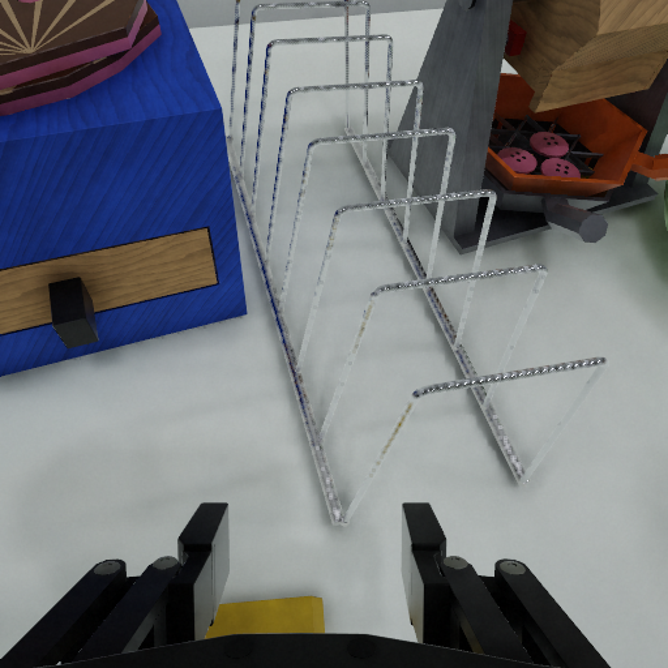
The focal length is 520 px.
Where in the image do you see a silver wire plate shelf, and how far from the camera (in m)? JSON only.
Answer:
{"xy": [465, 364], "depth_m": 0.254}

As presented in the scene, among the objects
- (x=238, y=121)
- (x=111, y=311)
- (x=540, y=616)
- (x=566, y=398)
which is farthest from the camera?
(x=238, y=121)

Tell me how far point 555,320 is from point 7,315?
10.17 inches

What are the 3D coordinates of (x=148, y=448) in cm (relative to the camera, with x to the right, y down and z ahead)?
(-8.0, 4.9, 22.6)

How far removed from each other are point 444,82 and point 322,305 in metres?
0.129

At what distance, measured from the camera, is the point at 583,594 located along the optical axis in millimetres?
205

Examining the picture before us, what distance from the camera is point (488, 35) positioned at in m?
0.232

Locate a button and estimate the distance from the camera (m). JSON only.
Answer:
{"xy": [544, 144], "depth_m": 0.316}

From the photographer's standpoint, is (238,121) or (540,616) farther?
(238,121)

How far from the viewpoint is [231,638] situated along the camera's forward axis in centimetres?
7.1

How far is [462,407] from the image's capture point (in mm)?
247

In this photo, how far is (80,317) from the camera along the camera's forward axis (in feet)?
0.645

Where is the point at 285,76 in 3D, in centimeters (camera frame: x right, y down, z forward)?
(-3.7, -19.3, 39.3)

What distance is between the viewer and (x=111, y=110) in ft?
0.550

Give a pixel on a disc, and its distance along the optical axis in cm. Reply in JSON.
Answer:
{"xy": [22, 97], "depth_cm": 16.1}

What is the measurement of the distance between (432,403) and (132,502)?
0.137 metres

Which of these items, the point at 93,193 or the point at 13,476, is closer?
the point at 93,193

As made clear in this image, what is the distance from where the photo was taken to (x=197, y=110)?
0.559 feet

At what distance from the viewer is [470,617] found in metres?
0.082

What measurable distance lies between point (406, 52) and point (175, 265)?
1.016 feet
